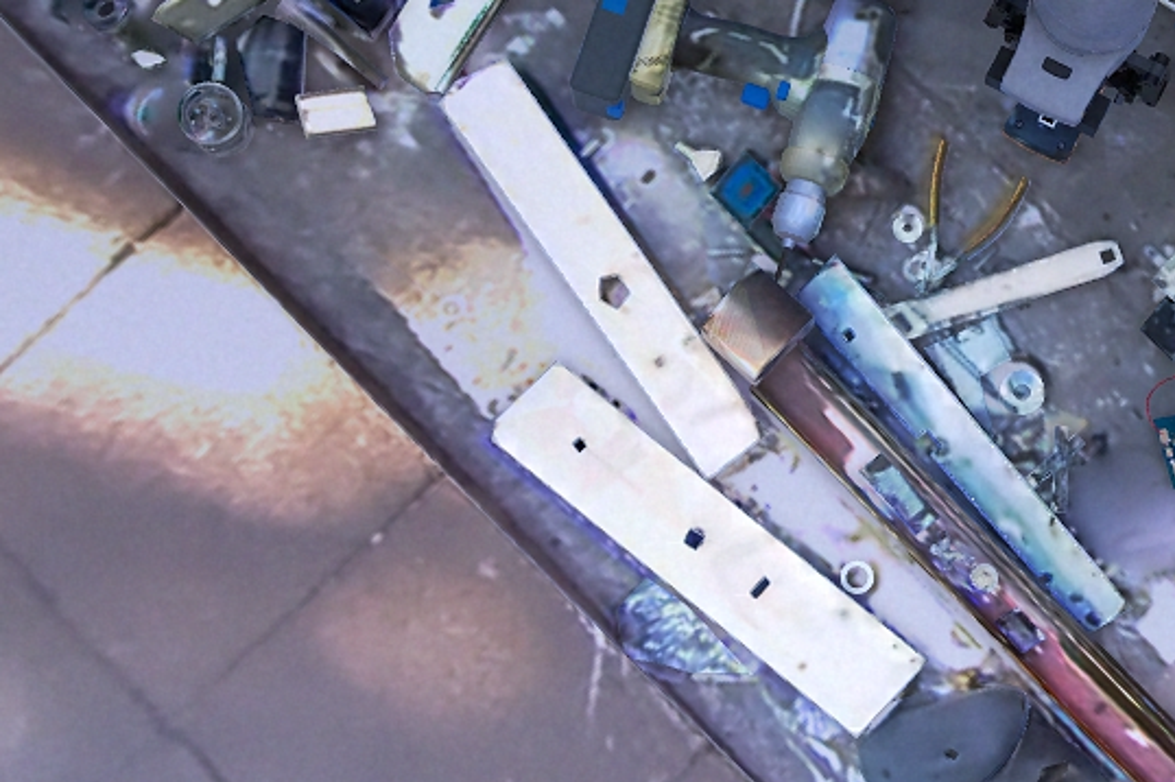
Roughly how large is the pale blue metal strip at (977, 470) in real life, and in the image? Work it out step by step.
True size: about 36.1 cm
Edge pixels: (813, 275), (1105, 622)
Size in the image = sqrt((1105 - 813)^2 + (622 - 275)^2) = 454 px
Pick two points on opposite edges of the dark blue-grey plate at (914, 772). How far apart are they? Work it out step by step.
True size: about 13.9 cm
Edge pixels: (860, 775), (1028, 719)
Size in the image = sqrt((1028 - 860)^2 + (775 - 719)^2) = 177 px
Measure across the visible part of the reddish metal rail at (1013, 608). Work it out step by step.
True size: about 5.8 cm
Edge pixels: (987, 635), (1040, 583)
Size in the image = sqrt((1040 - 987)^2 + (635 - 583)^2) = 74 px
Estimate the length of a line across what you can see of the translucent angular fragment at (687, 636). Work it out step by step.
True size: about 4.9 cm
Edge pixels: (659, 665), (703, 621)
Size in the image = sqrt((703 - 659)^2 + (665 - 621)^2) = 62 px
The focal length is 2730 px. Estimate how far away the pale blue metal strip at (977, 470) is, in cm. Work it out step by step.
Distance from the camera = focal length * true size / size in the image = 2730 * 36.1 / 454 = 217.1 cm
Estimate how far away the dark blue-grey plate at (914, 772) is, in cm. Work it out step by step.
Distance from the camera = focal length * true size / size in the image = 2730 * 13.9 / 177 = 214.4 cm
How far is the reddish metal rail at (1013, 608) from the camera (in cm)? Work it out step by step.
Distance from the camera = focal length * true size / size in the image = 2730 * 5.8 / 74 = 214.0 cm
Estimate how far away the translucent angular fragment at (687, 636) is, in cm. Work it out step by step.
Distance from the camera = focal length * true size / size in the image = 2730 * 4.9 / 62 = 215.8 cm
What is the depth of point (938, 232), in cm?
219.8
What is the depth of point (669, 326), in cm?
220.0
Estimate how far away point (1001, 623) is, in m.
2.14
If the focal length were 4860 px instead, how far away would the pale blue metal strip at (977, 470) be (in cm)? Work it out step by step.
Distance from the camera = focal length * true size / size in the image = 4860 * 36.1 / 454 = 386.4 cm
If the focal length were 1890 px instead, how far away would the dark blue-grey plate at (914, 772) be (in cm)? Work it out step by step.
Distance from the camera = focal length * true size / size in the image = 1890 * 13.9 / 177 = 148.4 cm
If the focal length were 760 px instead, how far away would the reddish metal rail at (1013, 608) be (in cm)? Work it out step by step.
Distance from the camera = focal length * true size / size in the image = 760 * 5.8 / 74 = 59.6 cm
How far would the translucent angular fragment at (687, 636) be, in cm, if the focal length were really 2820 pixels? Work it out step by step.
Distance from the camera = focal length * true size / size in the image = 2820 * 4.9 / 62 = 222.9 cm
